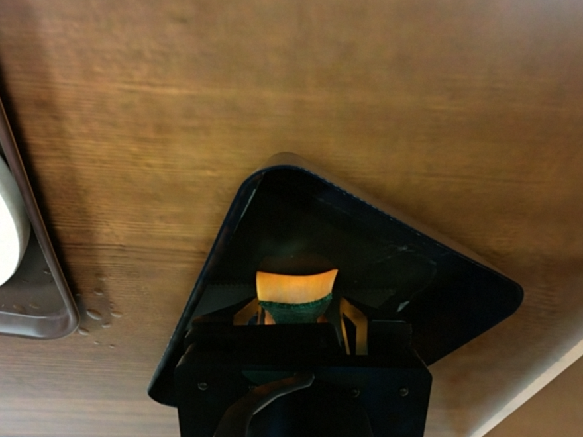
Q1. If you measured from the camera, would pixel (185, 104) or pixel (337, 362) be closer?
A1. When pixel (185, 104) and pixel (337, 362) are compared by distance to the camera, the closer is pixel (337, 362).

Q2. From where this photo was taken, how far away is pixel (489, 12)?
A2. The distance from the camera to pixel (489, 12) is 118 mm.

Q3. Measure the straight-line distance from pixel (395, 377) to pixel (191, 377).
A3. The vector from pixel (395, 377) to pixel (191, 377) has a length of 79 mm.

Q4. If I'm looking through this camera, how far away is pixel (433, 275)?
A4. The photo places pixel (433, 275) at a depth of 195 mm.

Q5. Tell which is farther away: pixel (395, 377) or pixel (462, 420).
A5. Comparing pixel (462, 420) and pixel (395, 377), the more distant object is pixel (462, 420).

